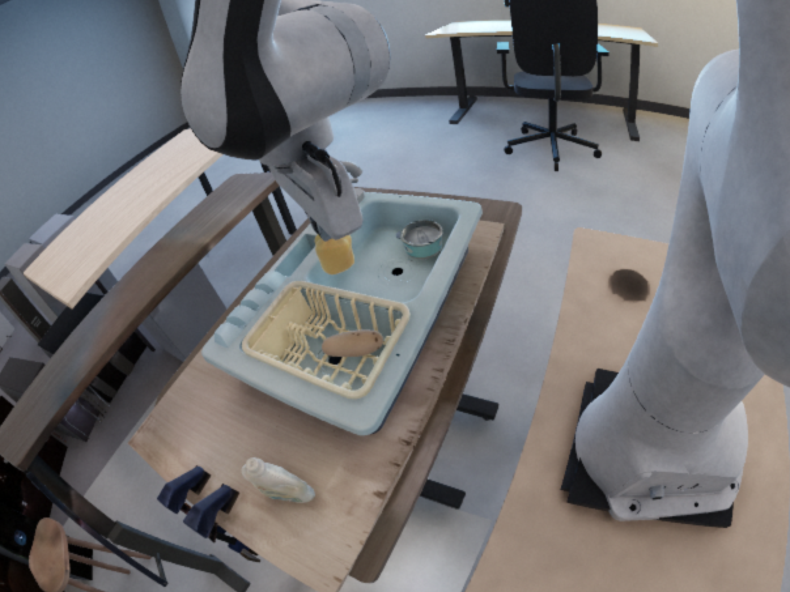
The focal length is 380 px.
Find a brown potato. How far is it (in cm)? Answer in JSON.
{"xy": [343, 344], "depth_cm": 45.0}
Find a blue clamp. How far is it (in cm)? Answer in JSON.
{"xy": [204, 522], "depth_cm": 33.0}
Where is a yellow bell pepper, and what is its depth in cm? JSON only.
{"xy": [335, 251], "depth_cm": 47.9}
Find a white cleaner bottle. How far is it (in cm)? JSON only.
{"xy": [281, 480], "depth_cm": 32.9}
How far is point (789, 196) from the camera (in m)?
0.07
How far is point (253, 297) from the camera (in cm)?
49.5
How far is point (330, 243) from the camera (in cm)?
47.9
